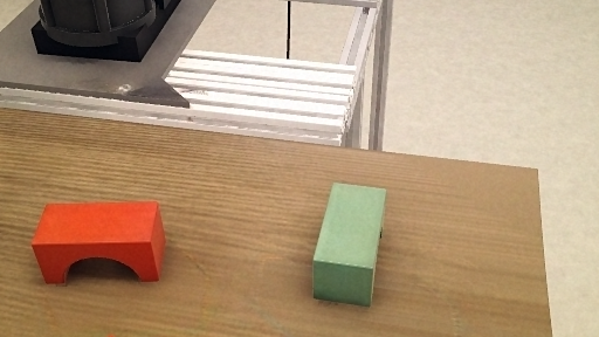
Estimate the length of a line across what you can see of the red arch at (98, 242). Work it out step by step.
Real span ≈ 6.9 cm
Edges: (31, 244), (166, 241)
Apparent span = √((166 − 31)² + (244 − 241)²) = 135 px
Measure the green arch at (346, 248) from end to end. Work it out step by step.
Real span ≈ 6.5 cm
Edges: (338, 302), (357, 186)
Apparent span = √((357 − 338)² + (302 − 186)²) = 118 px
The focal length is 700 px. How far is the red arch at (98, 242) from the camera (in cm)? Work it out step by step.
Distance = focal length × real span ÷ apparent span = 700 × 6.9 ÷ 135 = 35.8 cm
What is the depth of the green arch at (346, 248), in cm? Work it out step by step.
Distance = focal length × real span ÷ apparent span = 700 × 6.5 ÷ 118 = 38.6 cm
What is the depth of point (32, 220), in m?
0.414
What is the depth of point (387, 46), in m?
0.927
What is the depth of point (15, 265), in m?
0.388
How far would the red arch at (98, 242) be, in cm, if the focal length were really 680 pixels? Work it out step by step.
Distance = focal length × real span ÷ apparent span = 680 × 6.9 ÷ 135 = 34.8 cm
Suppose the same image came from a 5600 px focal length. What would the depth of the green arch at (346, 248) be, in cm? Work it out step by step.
Distance = focal length × real span ÷ apparent span = 5600 × 6.5 ÷ 118 = 308.5 cm
